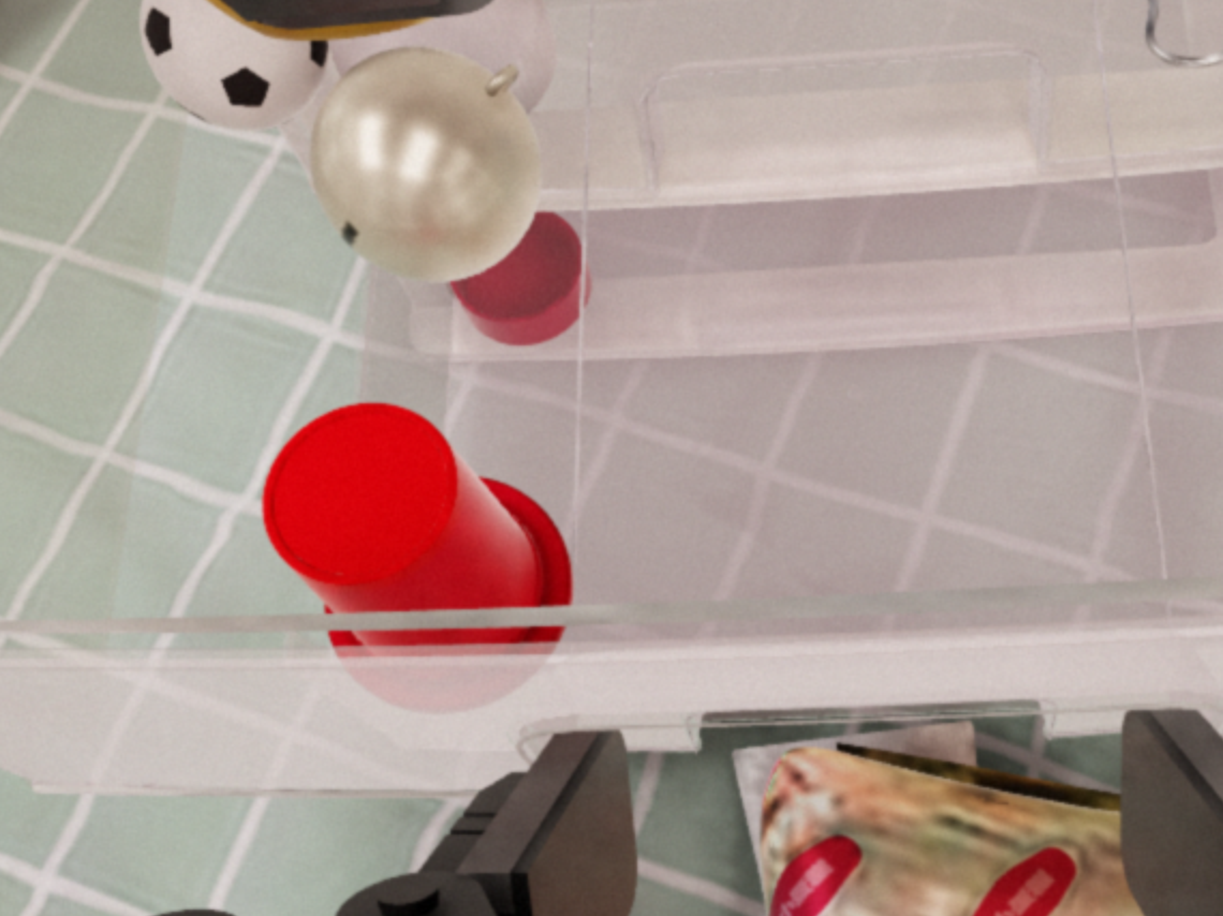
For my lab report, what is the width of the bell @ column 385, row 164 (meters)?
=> Best guess: 0.028 meters.
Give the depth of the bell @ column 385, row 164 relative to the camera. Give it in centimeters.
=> 16.1 centimeters or so.
